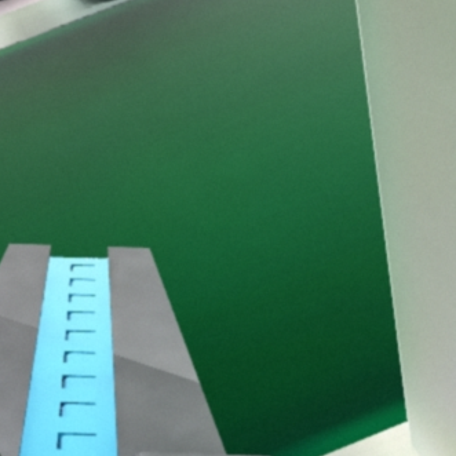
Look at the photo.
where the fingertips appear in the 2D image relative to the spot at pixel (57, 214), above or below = below
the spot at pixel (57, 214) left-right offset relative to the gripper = 9 millimeters to the left
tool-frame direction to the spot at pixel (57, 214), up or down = down
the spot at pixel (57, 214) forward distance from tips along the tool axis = 212 millimeters
